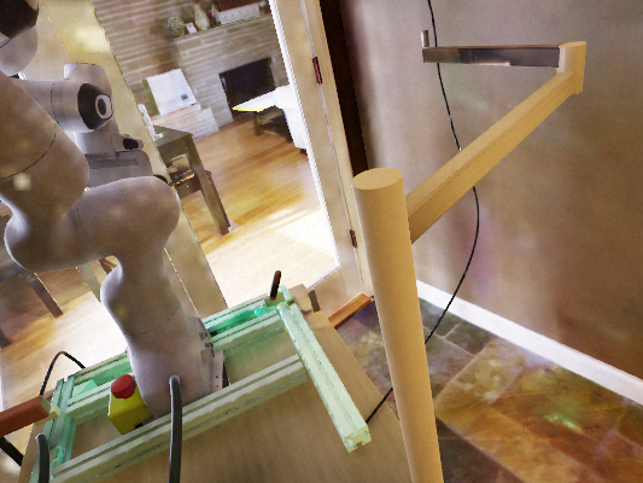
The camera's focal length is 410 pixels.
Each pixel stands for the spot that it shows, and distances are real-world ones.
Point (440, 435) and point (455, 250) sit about 0.68 m from each other.
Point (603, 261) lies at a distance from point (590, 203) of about 0.19 m.
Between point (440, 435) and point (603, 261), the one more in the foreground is point (603, 261).
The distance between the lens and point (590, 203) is 1.12 m.
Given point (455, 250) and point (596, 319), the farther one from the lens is point (455, 250).
